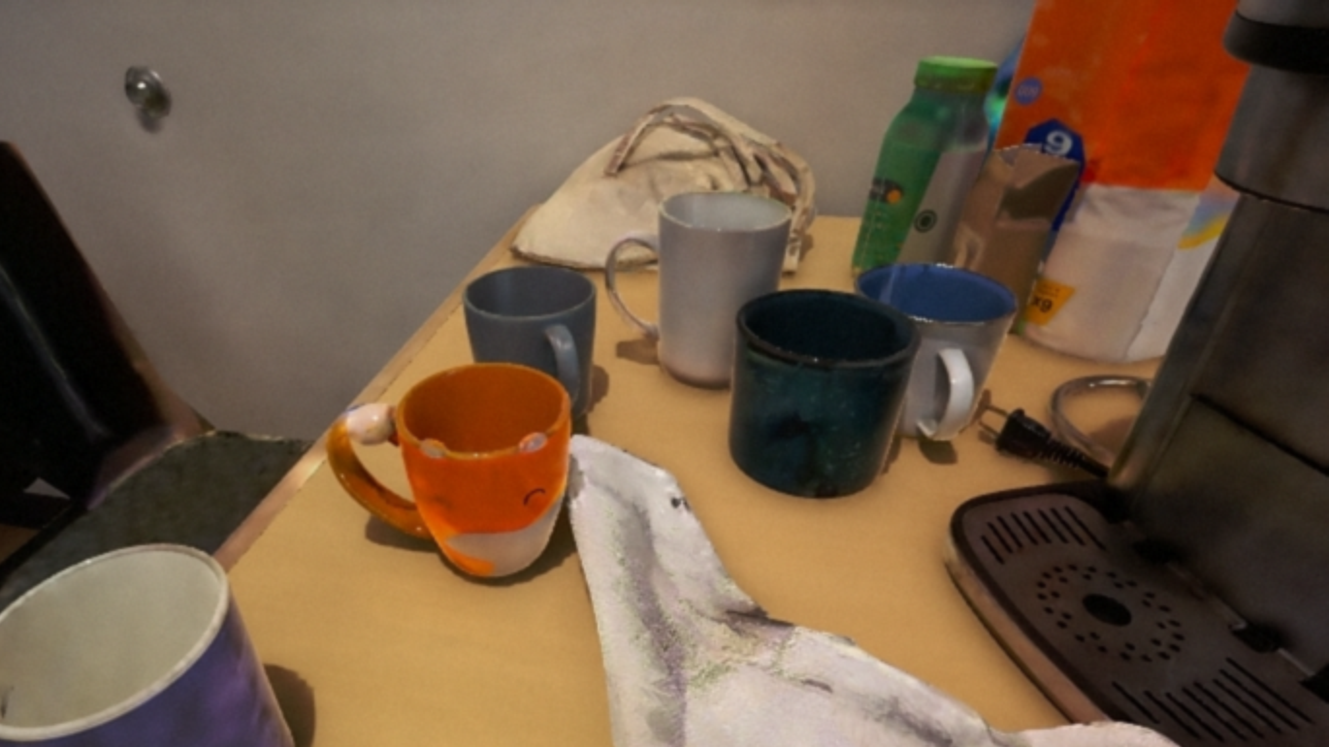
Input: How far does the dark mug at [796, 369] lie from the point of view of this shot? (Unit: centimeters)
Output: Approximately 37.7 centimeters.
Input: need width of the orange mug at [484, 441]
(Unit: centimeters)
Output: Roughly 12.0 centimeters.
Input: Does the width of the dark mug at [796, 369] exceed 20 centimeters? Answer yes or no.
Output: no
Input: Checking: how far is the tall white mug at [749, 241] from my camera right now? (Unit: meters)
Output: About 0.456 meters.
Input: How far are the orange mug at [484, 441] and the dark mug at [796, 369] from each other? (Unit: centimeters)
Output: It's about 17.6 centimeters.
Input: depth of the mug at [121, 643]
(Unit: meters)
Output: That's 0.276 meters.
